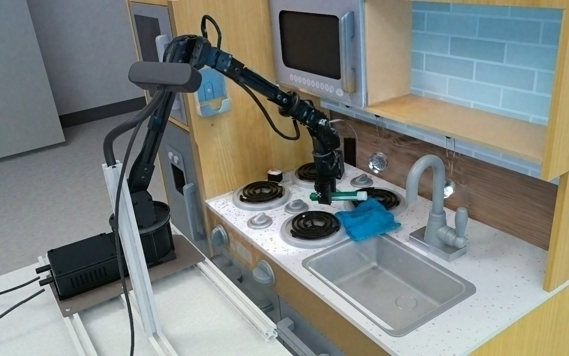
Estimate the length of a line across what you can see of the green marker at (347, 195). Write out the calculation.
Real span ≈ 7.0 cm
Endpoints: (331, 196), (367, 195)
Apparent span = √((367 - 331)² + (196 - 195)²) = 36 px
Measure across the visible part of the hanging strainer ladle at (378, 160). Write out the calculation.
Real span ≈ 4.9 cm
Endpoints: (378, 151), (378, 173)
Apparent span = 173 - 151 = 22 px
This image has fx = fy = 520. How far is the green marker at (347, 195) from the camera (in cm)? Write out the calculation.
Depth = focal length · real span / apparent span = 520 · 7.0 / 36 = 101.1 cm
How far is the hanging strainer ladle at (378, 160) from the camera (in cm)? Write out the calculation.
Depth = focal length · real span / apparent span = 520 · 4.9 / 22 = 115.8 cm
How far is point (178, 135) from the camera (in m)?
1.237
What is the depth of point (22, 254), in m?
2.253
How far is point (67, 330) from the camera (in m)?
0.756
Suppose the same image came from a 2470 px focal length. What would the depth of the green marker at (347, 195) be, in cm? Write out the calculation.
Depth = focal length · real span / apparent span = 2470 · 7.0 / 36 = 480.3 cm
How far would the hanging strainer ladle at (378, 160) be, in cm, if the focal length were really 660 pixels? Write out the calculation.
Depth = focal length · real span / apparent span = 660 · 4.9 / 22 = 147.0 cm
